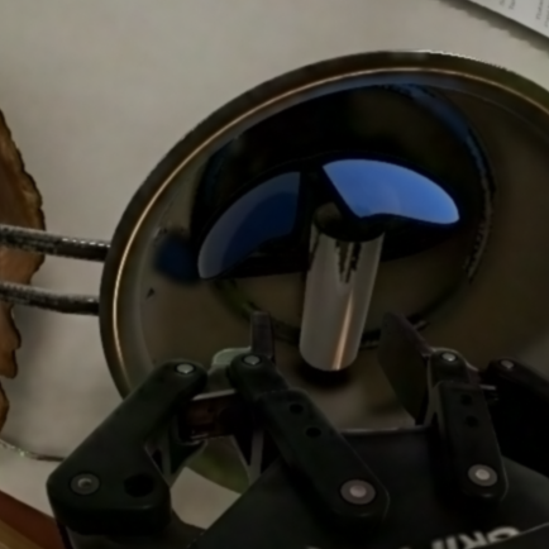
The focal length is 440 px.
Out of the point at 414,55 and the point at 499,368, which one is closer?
the point at 414,55

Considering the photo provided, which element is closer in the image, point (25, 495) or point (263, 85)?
point (263, 85)

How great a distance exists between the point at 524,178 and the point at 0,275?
24.4 centimetres

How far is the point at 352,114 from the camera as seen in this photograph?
18.7 centimetres

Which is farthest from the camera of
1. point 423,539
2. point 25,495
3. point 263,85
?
point 25,495

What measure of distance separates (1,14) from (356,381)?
263 mm

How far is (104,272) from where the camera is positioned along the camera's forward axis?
0.111 metres

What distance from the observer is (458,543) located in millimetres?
63

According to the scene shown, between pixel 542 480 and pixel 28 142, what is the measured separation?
0.248m

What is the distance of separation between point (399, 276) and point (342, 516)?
0.177m

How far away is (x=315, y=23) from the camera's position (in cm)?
16.9

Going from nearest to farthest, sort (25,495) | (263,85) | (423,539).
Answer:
(423,539)
(263,85)
(25,495)

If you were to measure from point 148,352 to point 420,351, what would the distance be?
90mm

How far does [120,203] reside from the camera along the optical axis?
214mm

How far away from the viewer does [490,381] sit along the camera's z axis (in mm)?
122

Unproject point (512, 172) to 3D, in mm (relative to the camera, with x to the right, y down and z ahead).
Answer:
(103, -41, 167)

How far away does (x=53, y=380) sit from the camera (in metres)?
0.284

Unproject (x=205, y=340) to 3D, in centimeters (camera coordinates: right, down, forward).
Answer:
(-3.1, 3.0, 19.7)

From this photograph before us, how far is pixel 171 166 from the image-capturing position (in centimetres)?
9.6

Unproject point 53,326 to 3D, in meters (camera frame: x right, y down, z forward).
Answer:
(-0.141, 0.036, 0.258)

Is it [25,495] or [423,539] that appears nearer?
[423,539]

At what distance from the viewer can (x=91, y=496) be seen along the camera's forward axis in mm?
68
